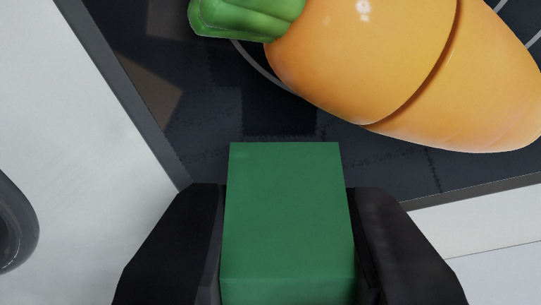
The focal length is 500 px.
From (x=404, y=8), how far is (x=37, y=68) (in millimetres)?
101

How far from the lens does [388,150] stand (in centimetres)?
15.4

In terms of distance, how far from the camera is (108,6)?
12.2cm

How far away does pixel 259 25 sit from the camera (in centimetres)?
9.0

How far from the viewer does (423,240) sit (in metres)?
0.10

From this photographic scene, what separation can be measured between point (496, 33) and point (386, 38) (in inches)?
1.03

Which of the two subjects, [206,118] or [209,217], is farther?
[206,118]

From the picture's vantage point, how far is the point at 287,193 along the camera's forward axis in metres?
0.11

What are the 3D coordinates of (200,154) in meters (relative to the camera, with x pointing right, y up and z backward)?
(-0.022, -0.001, -0.155)

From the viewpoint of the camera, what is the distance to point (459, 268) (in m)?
0.19

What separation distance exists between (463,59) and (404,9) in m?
0.02

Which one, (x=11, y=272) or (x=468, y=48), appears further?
(x=11, y=272)

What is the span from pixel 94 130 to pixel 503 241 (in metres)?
0.15

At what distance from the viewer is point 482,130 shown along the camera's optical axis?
4.13 inches

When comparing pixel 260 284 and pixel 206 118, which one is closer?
pixel 260 284

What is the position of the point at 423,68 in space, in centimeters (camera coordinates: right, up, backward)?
(2.8, 1.5, -9.2)

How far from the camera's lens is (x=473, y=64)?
0.311ft
